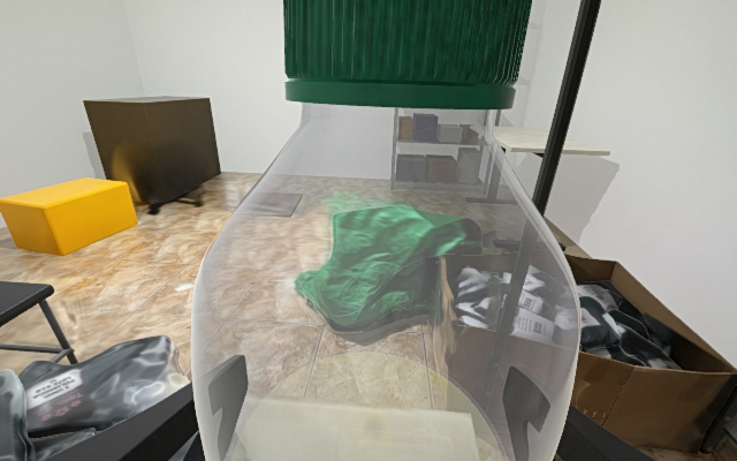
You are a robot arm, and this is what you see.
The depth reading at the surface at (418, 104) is 46 mm.
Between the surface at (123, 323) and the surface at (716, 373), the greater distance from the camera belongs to the surface at (123, 323).
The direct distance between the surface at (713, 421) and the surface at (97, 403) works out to 1589 mm.
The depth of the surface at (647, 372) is 932 mm.
